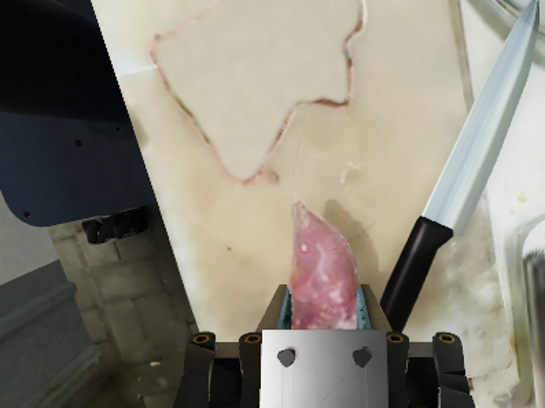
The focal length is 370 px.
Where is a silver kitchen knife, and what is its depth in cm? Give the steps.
Pixel: (503, 91)
Opposite edges: (450, 153), (491, 173)
Apparent size = √((491 − 450)² + (173 − 153)²) = 46 px
Physical size ≈ 3.1 cm
Depth = focal length × physical size ÷ apparent size = 370 × 3.1 ÷ 46 = 24.9 cm
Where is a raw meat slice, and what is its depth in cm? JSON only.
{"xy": [312, 228], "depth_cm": 19.3}
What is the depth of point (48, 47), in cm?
42.2
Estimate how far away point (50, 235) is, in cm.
103.7
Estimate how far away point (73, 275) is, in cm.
106.2
